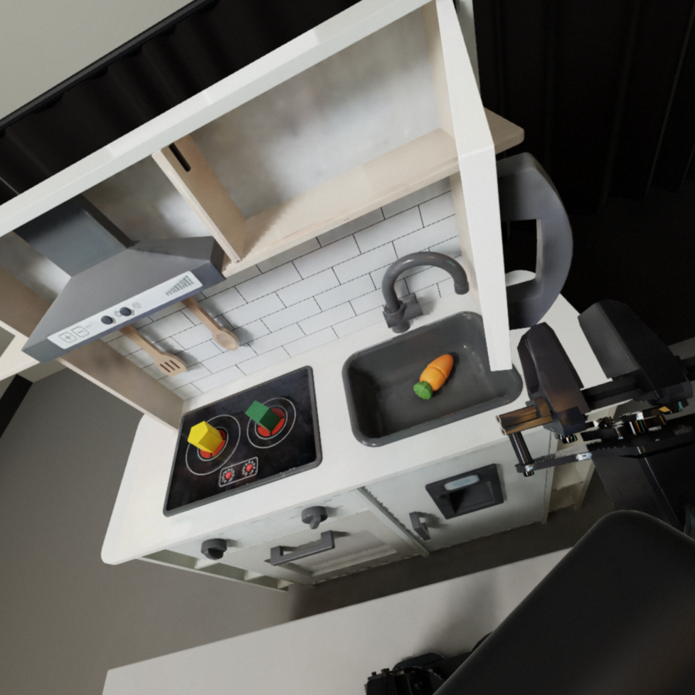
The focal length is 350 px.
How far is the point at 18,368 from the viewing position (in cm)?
44.9

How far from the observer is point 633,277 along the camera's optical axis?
44.04 inches

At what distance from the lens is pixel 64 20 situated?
1.159m

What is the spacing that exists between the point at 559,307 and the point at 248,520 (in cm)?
54.2

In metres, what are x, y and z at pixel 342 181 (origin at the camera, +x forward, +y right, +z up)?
(0.430, -0.006, 0.204)

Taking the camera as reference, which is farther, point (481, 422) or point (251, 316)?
point (251, 316)

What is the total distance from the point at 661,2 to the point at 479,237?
56.09 inches

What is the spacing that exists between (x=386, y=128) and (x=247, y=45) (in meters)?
0.763

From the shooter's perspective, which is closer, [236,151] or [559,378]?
[559,378]

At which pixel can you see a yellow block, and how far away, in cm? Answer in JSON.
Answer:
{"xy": [210, 436], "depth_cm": 57.0}

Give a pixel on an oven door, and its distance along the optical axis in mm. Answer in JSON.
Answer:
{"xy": [313, 548], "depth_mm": 600}

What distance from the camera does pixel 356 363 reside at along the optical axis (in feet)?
1.983

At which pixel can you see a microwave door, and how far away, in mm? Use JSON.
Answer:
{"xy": [481, 173], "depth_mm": 118}

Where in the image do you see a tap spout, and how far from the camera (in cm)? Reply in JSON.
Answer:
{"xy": [431, 258], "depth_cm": 48.0}

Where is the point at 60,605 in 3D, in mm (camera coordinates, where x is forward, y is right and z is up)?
(1167, -953, -856)

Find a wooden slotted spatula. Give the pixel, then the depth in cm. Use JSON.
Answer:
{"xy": [163, 363], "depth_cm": 59.4}

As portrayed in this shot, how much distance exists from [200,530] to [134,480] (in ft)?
0.647

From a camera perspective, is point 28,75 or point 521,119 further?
point 28,75

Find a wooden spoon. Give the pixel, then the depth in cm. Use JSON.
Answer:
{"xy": [223, 334], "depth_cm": 56.6}

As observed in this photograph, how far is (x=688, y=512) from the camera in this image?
0.121 meters

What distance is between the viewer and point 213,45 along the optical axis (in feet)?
2.919

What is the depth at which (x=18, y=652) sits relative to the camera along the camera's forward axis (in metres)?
1.118

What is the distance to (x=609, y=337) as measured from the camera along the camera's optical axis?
0.166 m
